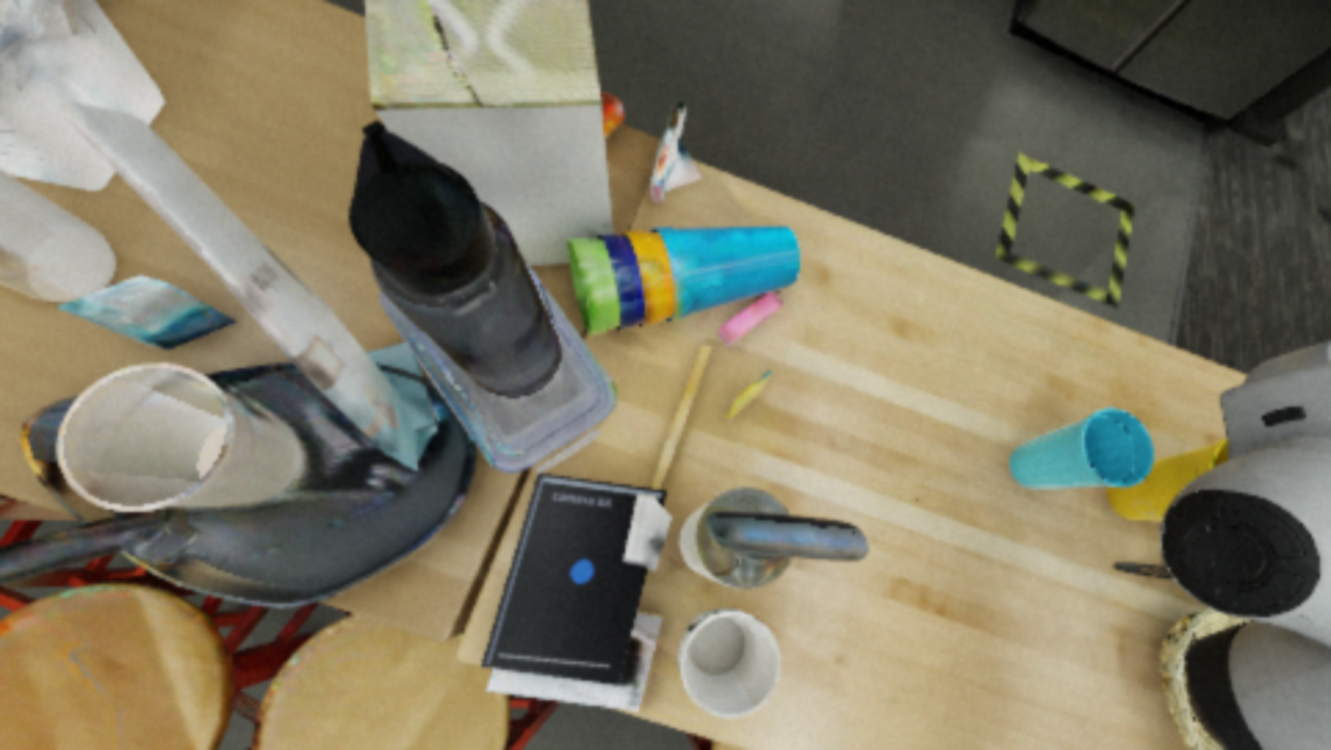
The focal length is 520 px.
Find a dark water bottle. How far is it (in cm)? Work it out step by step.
Position in the image: (505, 341)
Endpoints: (431, 339), (533, 281)
Size in the image = sqrt((533 - 431)**2 + (339 - 281)**2) = 117 px
Actual size ~ 7.6 cm
Depth = focal length * actual size / size in the image = 520 * 7.6 / 117 = 33.8 cm
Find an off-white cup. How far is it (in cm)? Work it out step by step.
Position in the image: (164, 413)
Endpoints: (178, 365), (178, 506)
Size in the image = 506 - 365 = 141 px
Actual size ~ 11.1 cm
Depth = focal length * actual size / size in the image = 520 * 11.1 / 141 = 40.9 cm
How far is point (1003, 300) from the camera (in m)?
0.639
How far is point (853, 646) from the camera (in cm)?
54.0
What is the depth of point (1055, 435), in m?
0.533
